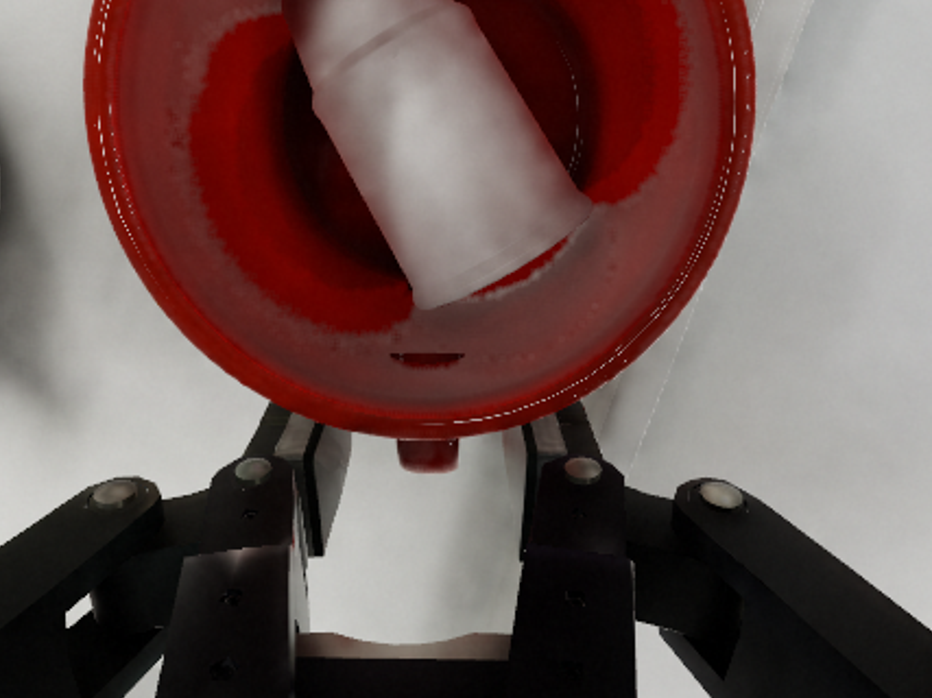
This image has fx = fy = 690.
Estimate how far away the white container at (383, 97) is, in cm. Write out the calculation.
Real size: about 3.7 cm
Edge pixels: (342, 159), (499, 60)
Size in the image = sqrt((499 - 342)^2 + (159 - 60)^2) = 186 px
Distance = focal length * real size / size in the image = 690 * 3.7 / 186 = 13.7 cm
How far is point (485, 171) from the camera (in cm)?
13.2
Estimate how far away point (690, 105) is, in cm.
10.2
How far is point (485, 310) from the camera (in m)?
0.150
